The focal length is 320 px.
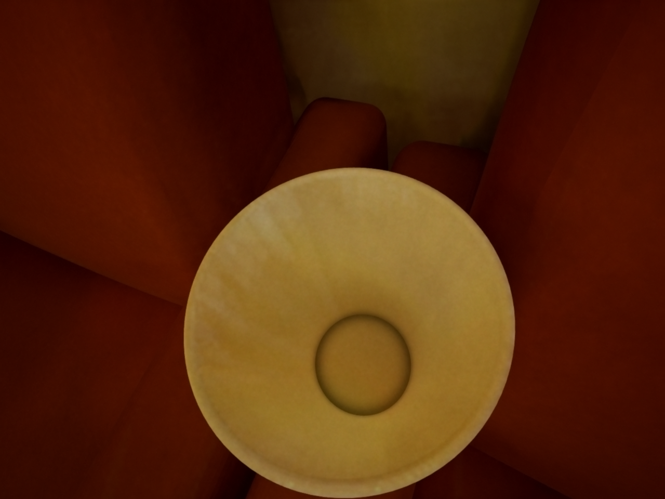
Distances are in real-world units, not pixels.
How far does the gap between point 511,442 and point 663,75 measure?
0.19 m

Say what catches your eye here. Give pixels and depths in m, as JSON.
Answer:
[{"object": "white paper cup", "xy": [380, 278], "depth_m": 0.155}]

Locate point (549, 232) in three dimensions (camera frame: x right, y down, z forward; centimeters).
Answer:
(6.5, -0.5, 9.7)

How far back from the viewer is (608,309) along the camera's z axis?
0.10 m

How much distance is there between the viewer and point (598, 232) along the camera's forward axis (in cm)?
8.7

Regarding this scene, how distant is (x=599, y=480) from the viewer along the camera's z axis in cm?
16.2

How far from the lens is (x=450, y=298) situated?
0.11m

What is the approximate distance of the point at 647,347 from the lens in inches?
3.88

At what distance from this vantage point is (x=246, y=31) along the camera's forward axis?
0.18m

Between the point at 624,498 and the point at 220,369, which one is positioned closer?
the point at 220,369

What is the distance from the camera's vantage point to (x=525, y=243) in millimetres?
106

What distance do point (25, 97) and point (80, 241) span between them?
13.8 centimetres

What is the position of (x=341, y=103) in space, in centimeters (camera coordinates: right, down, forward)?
(0.8, -13.2, 29.2)

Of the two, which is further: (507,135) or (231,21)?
(231,21)

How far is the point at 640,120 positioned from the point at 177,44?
17.4 centimetres

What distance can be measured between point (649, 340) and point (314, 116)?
26.3 cm

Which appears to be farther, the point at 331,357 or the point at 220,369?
the point at 331,357

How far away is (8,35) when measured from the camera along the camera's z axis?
14.8 centimetres
